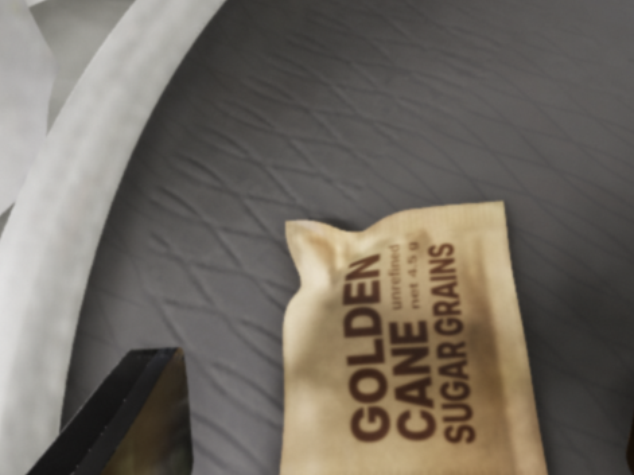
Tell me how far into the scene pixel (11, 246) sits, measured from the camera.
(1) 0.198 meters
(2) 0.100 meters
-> (2)
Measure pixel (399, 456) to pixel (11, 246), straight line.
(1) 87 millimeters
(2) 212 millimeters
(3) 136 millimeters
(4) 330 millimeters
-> (1)
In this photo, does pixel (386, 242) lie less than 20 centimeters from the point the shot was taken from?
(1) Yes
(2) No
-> (1)
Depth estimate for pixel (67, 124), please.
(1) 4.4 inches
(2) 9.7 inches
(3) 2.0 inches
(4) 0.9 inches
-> (1)
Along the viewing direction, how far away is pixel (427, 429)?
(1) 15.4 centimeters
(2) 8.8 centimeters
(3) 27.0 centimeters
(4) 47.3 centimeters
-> (2)
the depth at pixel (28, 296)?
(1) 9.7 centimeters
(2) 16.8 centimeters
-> (1)
